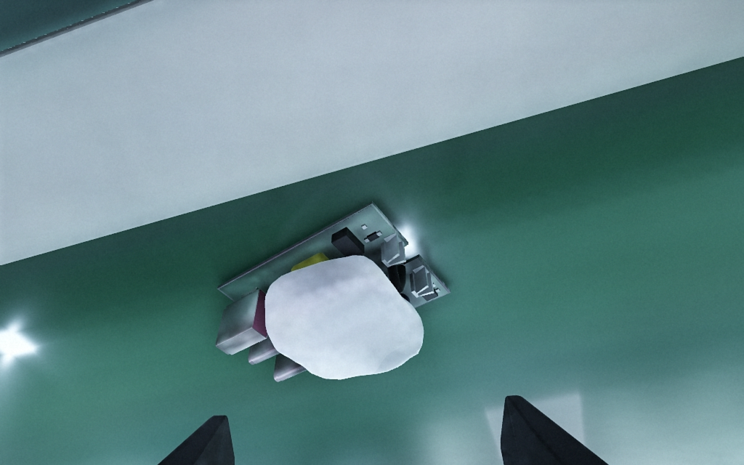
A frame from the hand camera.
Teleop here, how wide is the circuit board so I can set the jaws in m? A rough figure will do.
0.04 m
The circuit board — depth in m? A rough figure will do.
0.12 m
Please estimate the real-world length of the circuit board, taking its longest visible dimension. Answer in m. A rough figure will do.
0.05 m
